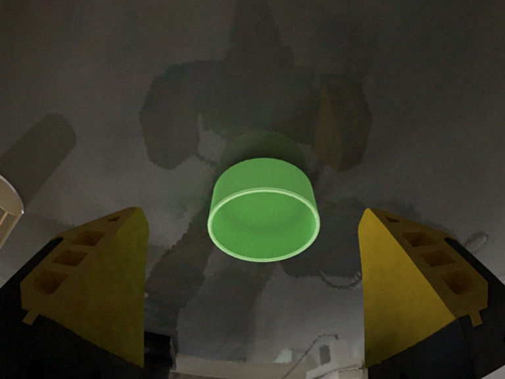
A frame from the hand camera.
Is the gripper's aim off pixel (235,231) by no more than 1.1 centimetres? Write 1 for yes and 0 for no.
0

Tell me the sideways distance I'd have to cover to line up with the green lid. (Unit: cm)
Right by 0.4 centimetres

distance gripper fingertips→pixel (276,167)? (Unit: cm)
2.3 centimetres

